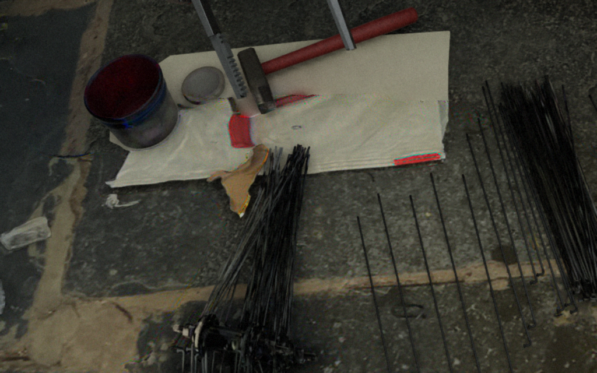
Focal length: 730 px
Find the depth of the laced hub at (x=237, y=342). Report lengths in cm. Say it as you would aloud.

Seventy centimetres

Distance, the laced hub at (x=237, y=342) to the black spokes at (x=276, y=360)? Report lengths in cm. Say it as you would aloud.

Five centimetres

Which has the lower depth value, the spot at (x=554, y=330) or the spot at (x=485, y=96)?

The spot at (x=554, y=330)

In the actual world, the round lid at (x=204, y=83) is how far from the spot at (x=202, y=65)? Report lengths in cm. Say it as you would aloud.

Four centimetres

